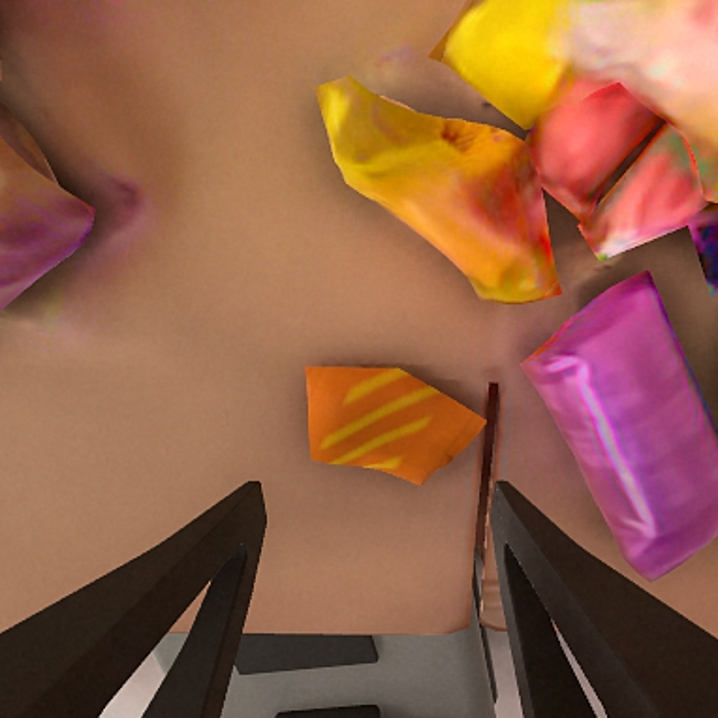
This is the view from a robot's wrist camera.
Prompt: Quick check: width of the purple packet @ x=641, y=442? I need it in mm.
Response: Roughly 38 mm.

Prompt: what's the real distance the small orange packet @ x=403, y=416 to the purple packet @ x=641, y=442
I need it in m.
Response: Roughly 0.064 m.

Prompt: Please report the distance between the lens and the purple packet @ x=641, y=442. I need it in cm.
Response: Roughly 11.8 cm.

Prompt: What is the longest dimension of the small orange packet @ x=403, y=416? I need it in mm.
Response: Roughly 47 mm.

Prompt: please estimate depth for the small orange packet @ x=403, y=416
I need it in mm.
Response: Roughly 126 mm.

